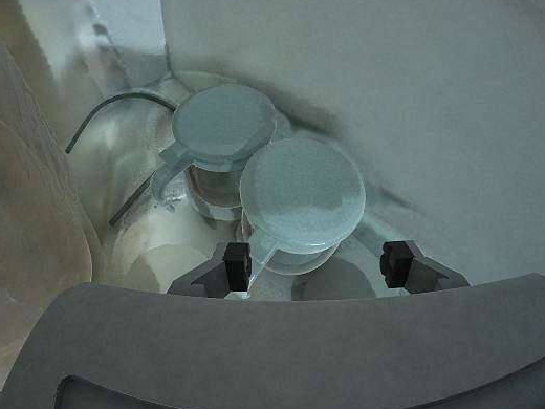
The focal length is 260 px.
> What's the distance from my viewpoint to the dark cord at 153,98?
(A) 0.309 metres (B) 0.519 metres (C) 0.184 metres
A
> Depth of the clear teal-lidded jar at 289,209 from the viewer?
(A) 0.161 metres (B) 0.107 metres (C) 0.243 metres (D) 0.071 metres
A
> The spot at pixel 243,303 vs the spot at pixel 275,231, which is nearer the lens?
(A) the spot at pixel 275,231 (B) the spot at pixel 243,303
B
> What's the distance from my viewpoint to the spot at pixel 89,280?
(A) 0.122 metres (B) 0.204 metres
B
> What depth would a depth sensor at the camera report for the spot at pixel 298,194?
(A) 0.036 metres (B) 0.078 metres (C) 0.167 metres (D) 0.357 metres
C
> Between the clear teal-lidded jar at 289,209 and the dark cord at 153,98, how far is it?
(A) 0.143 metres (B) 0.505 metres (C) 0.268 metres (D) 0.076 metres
C
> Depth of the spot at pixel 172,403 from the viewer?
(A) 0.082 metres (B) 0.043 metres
B
